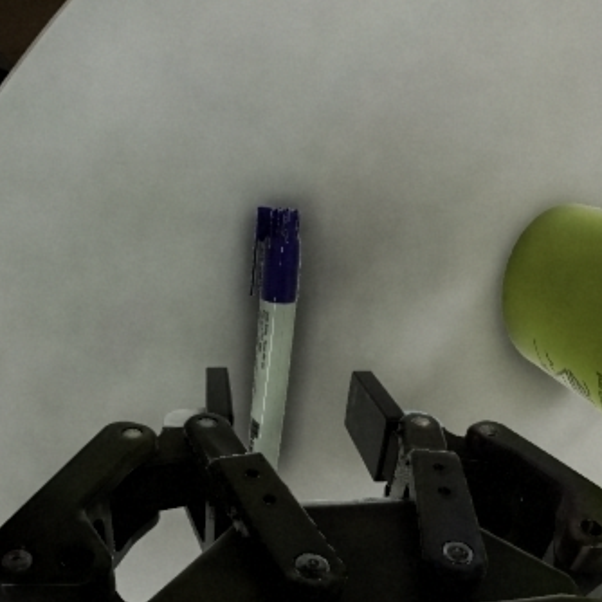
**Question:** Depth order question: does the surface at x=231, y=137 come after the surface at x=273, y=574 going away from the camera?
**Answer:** Yes

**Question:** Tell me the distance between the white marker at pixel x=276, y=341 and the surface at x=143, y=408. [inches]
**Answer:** 2.8 in

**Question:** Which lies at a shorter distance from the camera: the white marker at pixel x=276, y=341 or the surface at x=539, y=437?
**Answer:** The white marker at pixel x=276, y=341

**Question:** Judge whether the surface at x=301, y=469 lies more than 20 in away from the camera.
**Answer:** No

